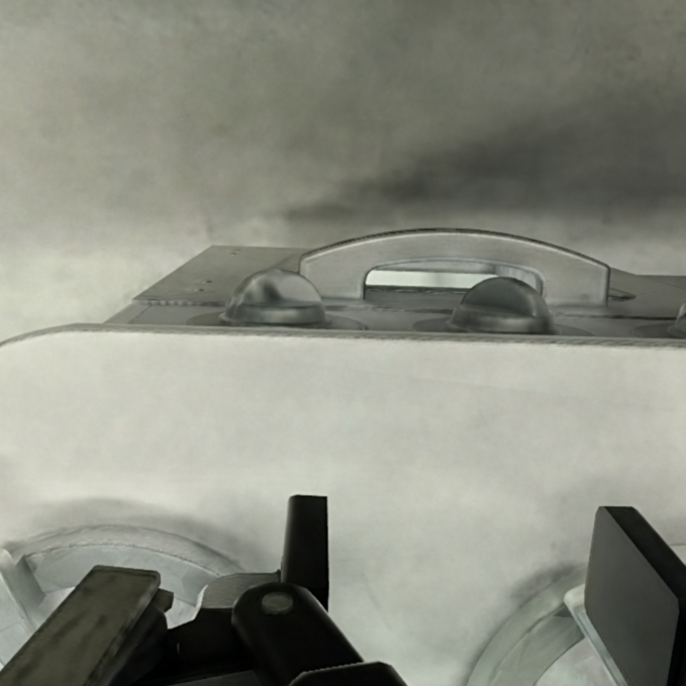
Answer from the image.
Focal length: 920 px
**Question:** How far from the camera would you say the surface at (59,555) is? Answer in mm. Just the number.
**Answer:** 254

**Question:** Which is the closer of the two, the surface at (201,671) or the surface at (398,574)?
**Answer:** surface at (201,671)

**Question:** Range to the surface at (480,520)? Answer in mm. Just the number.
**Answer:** 269

